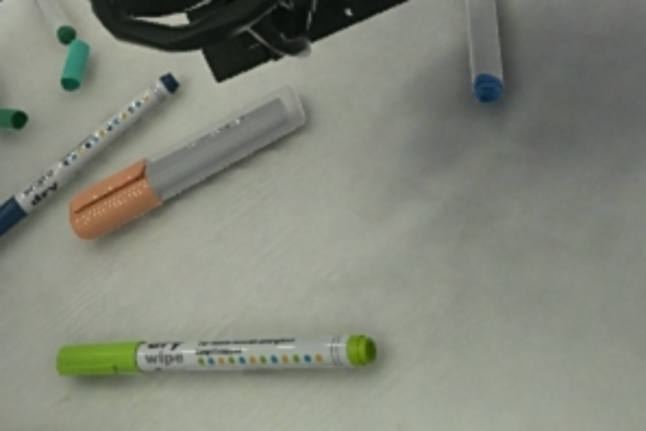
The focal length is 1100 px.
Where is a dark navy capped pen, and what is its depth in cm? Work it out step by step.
Pixel: (96, 144)
Edges: (19, 206), (175, 78)
Apparent size = √((175 - 19)² + (206 - 78)²) = 202 px
Physical size ≈ 10.2 cm
Depth = focal length · physical size / apparent size = 1100 · 10.2 / 202 = 55.5 cm
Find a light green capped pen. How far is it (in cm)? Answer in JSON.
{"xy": [329, 358], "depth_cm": 38.6}
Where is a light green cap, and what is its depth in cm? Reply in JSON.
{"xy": [75, 358], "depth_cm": 45.5}
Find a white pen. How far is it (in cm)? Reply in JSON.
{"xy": [486, 20], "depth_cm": 45.3}
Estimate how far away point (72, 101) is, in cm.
61.5
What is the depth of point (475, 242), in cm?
39.6
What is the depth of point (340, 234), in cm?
43.5
